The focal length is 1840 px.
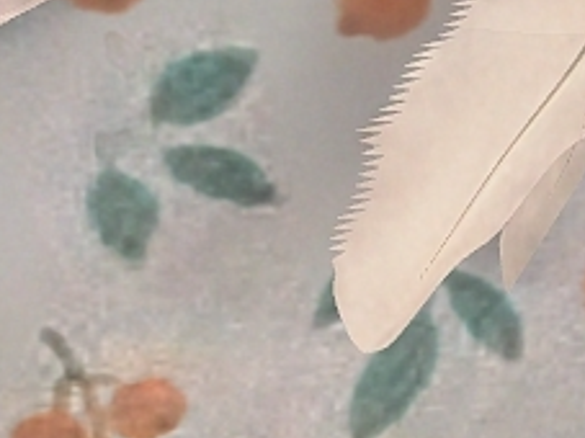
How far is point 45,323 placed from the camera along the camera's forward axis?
456 millimetres

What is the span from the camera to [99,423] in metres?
0.471

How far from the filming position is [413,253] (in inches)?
13.96

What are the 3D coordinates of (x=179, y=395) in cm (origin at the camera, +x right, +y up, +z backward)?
(-2.9, -4.5, -47.0)

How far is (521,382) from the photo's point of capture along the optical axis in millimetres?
479

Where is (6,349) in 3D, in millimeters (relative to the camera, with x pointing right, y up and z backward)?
(-71, -33, -458)

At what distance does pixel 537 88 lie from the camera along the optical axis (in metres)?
0.366

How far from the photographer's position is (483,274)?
1.519 feet

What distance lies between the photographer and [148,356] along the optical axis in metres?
0.464

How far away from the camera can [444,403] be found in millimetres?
479

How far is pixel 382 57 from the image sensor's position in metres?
0.434

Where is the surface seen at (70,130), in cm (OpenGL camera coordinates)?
(-5.2, 2.1, -43.4)
